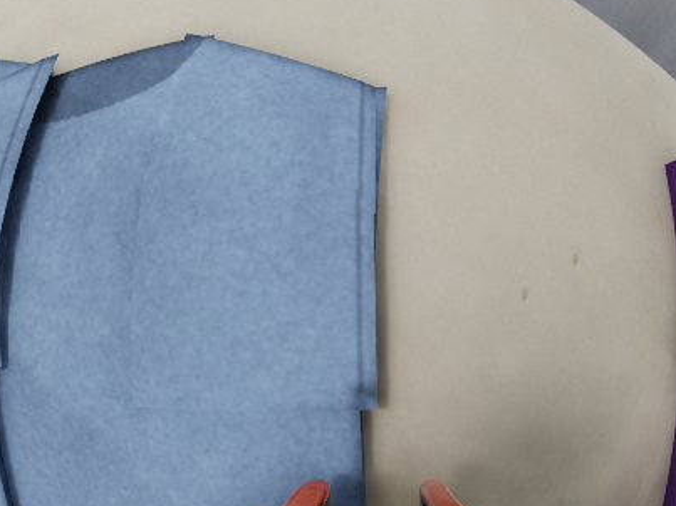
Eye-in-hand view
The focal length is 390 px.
> Report the depth value at the spot at [368, 211]. Give it in centimetres.
~13.5 centimeters
> For this image, determine the depth of the spot at [302, 79]. Give it in centimetres.
~14.2 centimeters
> Tell me the distance between the camera and the spot at [364, 376]. Give it in centimetres.
~12.4 centimeters
